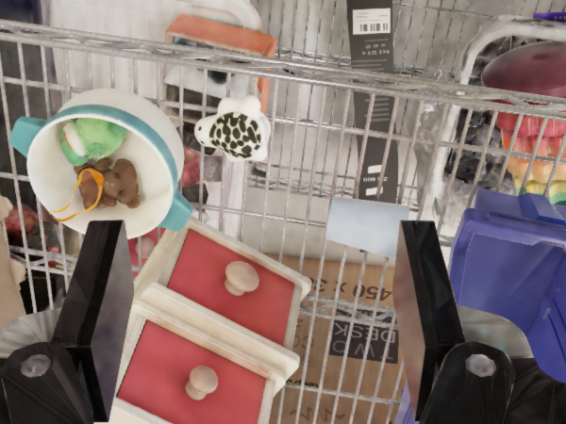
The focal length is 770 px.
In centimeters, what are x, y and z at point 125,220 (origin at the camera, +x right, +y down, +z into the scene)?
(-14.2, 0.8, 69.1)

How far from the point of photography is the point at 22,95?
1.098 m

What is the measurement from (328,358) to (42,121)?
925 millimetres

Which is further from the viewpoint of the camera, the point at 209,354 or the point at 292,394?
the point at 292,394

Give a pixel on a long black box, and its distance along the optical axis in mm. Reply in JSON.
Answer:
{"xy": [372, 45], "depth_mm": 1100}

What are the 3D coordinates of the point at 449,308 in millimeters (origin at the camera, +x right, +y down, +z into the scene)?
(31, 18, 141)

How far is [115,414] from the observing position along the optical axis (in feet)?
1.837

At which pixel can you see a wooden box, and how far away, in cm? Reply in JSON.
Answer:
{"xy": [232, 285], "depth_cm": 67.6}

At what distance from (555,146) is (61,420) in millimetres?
996

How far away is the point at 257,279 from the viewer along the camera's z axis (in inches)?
27.01

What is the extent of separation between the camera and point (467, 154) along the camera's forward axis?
116.9cm

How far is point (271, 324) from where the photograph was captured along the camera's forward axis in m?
0.687

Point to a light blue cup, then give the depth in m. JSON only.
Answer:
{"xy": [380, 222], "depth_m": 0.653}

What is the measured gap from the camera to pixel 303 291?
74.8 centimetres

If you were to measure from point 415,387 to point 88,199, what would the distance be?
57.9 centimetres

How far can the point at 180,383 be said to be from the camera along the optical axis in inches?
24.13

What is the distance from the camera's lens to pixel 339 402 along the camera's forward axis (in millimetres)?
1353

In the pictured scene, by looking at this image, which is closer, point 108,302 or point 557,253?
point 108,302

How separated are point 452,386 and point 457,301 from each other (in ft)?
1.601
